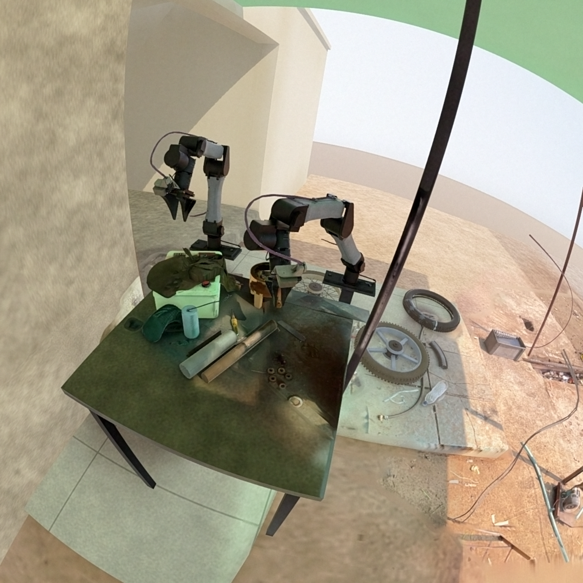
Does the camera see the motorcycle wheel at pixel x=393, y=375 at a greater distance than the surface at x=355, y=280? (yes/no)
yes

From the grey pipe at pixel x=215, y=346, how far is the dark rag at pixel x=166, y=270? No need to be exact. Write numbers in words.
thirty-three centimetres

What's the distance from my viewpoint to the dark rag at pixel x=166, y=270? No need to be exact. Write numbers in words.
ninety-three centimetres

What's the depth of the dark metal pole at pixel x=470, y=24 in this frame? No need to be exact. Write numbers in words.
forty-two centimetres

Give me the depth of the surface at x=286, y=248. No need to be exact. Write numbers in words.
seventy-six centimetres

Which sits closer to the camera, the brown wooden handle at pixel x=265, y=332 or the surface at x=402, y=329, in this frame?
the brown wooden handle at pixel x=265, y=332

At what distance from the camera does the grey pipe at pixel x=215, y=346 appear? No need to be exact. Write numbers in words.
eighty-one centimetres

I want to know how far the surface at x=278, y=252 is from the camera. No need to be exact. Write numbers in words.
seventy-five centimetres

